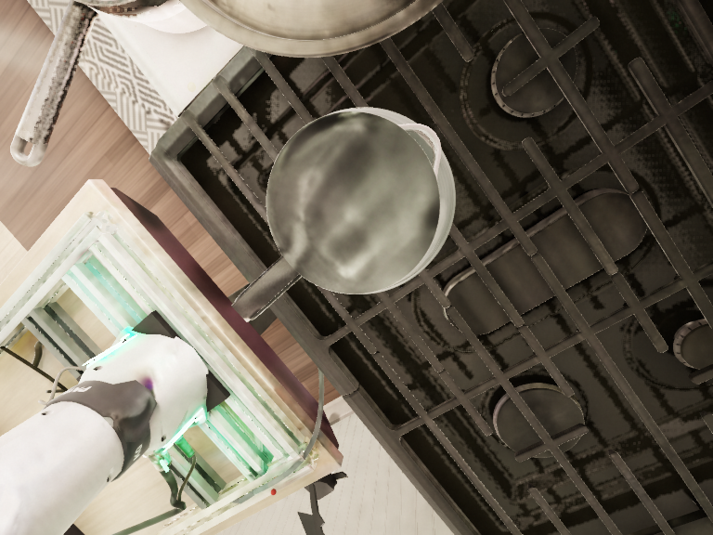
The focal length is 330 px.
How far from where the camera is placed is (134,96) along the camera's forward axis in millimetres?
1304

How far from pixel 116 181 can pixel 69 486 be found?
57.90 inches

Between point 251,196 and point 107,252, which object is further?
point 107,252

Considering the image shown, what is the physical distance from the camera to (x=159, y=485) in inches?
24.83

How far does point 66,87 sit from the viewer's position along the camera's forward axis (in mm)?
300

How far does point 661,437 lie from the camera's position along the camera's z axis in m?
0.36

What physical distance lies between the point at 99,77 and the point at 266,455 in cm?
157.8

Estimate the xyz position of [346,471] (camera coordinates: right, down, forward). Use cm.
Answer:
(-3.1, 65.4, 104.9)

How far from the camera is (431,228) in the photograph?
20.2 cm

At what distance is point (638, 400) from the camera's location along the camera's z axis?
354mm

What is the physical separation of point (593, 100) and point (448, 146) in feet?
0.49

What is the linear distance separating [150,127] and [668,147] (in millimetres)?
1585

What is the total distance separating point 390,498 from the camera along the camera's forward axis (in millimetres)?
844

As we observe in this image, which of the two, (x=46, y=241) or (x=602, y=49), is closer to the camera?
(x=602, y=49)

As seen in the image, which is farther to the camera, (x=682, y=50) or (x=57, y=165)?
(x=57, y=165)

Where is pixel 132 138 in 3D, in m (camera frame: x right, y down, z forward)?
(-0.931, -0.534, 1.357)

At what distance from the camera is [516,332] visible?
0.41 metres

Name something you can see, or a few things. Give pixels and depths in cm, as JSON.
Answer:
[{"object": "stove grate", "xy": [459, 521], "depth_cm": 43.0}, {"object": "metal cooking pan", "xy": [174, 17], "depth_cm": 30.8}]
